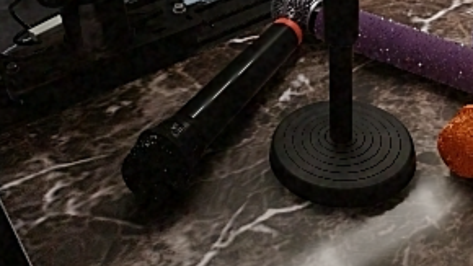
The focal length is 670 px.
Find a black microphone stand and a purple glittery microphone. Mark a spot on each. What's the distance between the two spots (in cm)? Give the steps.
Black microphone stand: at (374, 150), depth ≈ 50.0 cm
Purple glittery microphone: at (397, 43), depth ≈ 59.0 cm
Offset in the image plane ≈ 9.1 cm
Depth offset = 59.0 - 50.0 = 9.0 cm
Distance = √(offset in the image plane² + depth offset²) = √(9.1² + 9.0²) = 12.8 cm
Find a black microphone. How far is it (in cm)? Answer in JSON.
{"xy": [186, 131], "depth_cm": 50.8}
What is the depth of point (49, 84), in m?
0.615
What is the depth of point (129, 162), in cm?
48.7
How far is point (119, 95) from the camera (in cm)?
63.0
